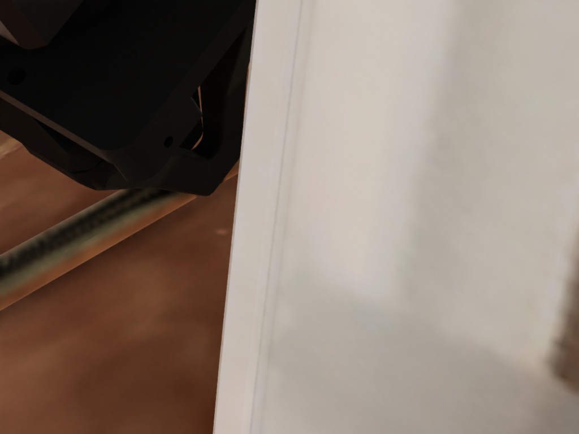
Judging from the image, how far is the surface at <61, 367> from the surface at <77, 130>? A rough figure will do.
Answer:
0.09 metres
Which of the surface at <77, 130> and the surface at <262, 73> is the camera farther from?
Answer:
The surface at <77, 130>
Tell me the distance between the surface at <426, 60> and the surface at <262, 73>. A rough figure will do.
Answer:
0.03 metres
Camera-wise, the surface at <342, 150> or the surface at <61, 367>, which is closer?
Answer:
The surface at <342, 150>
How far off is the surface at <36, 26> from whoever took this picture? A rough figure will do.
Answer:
0.28 metres
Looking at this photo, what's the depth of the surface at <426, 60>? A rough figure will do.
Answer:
0.23 metres
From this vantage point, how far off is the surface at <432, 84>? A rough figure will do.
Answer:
0.23 metres
